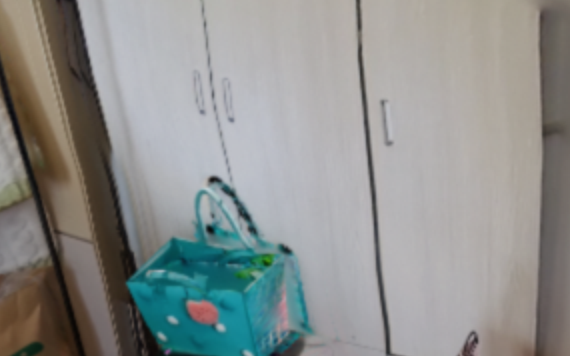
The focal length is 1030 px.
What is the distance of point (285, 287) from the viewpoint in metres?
2.228

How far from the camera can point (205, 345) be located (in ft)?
7.321

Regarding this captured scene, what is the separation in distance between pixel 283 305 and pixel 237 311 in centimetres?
14.0

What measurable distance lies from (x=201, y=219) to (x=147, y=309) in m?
0.226

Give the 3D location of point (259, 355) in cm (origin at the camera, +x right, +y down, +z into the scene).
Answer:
(-5.5, 37.6, 217.7)

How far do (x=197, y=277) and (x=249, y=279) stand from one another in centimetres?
11.0

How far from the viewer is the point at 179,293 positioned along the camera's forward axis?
7.106 ft

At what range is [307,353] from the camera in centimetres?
224.1

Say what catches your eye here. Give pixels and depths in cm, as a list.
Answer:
- teal handbag (201, 305): 216.1 cm

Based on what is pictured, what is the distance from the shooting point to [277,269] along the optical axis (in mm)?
2186

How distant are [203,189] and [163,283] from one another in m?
0.243

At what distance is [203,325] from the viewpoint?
7.196 feet

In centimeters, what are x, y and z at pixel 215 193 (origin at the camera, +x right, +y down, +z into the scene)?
(-14.8, 3.3, 219.4)

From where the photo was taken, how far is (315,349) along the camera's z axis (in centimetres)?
225.4

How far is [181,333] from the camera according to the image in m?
2.243
